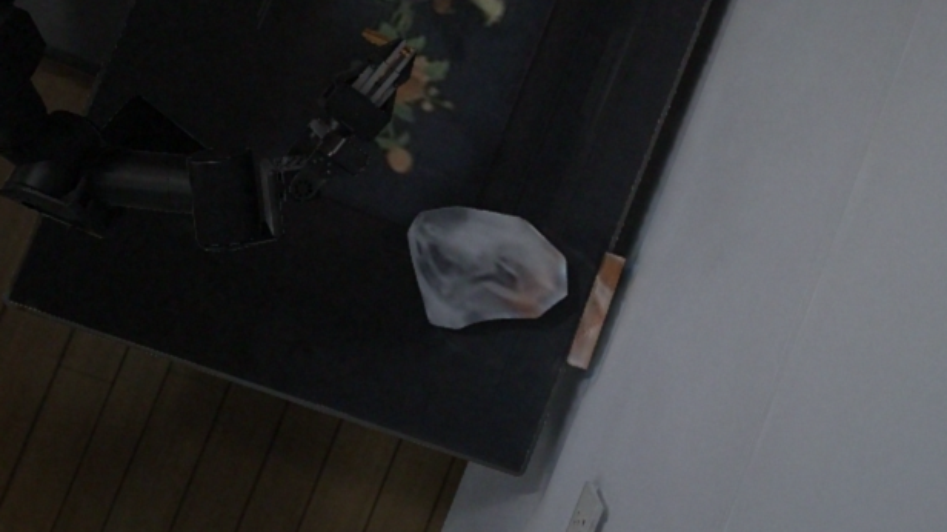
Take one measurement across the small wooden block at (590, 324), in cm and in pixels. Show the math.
Actual size ≈ 19.1 cm
Edges: (576, 365), (615, 255)
Apparent size = √((615 - 576)² + (365 - 255)²) = 117 px
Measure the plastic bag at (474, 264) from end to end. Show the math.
Actual size ≈ 23.7 cm
Edges: (415, 273), (560, 252)
Apparent size = √((560 - 415)² + (273 - 252)²) = 147 px
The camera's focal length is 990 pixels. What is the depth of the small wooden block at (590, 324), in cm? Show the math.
Distance = focal length · actual size / apparent size = 990 · 19.1 / 117 = 161.6 cm
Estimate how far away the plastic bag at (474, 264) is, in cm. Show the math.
Distance = focal length · actual size / apparent size = 990 · 23.7 / 147 = 159.6 cm
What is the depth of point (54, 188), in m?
1.261
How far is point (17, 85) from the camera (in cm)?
107.9
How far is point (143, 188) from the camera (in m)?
1.240
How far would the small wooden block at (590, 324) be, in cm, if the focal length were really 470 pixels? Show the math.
Distance = focal length · actual size / apparent size = 470 · 19.1 / 117 = 76.7 cm
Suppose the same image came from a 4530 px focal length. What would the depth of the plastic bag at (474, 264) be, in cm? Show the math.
Distance = focal length · actual size / apparent size = 4530 · 23.7 / 147 = 730.3 cm
